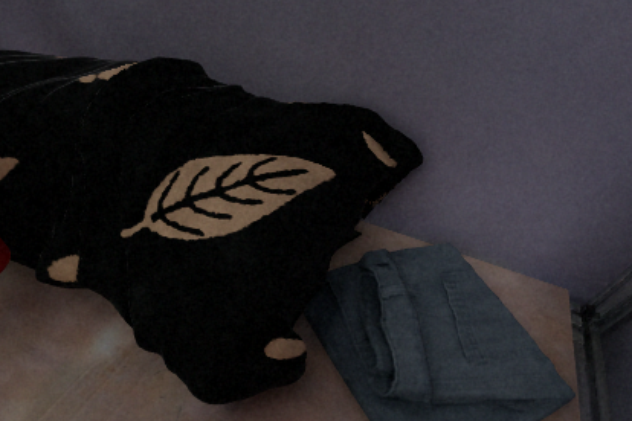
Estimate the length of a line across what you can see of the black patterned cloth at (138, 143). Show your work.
True size ≈ 29.9 cm
Endpoints: (39, 282), (198, 62)
Size in pixels = √((198 − 39)² + (282 − 62)²) = 271 px
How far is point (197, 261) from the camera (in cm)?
27.5
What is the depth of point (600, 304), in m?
0.442
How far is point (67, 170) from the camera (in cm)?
32.6
